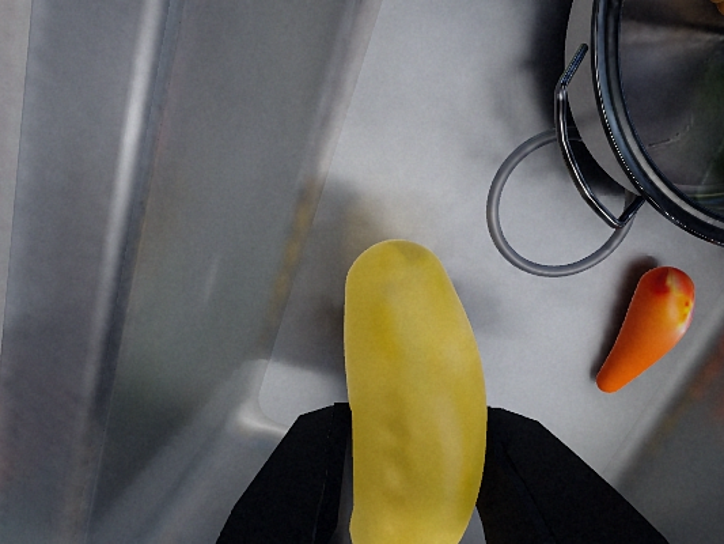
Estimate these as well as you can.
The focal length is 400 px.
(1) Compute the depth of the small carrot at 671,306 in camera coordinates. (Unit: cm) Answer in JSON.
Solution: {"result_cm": 10.9}
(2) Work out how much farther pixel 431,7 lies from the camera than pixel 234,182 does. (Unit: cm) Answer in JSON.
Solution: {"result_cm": 2.6}
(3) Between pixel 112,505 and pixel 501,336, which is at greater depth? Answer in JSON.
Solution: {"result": "pixel 501,336"}
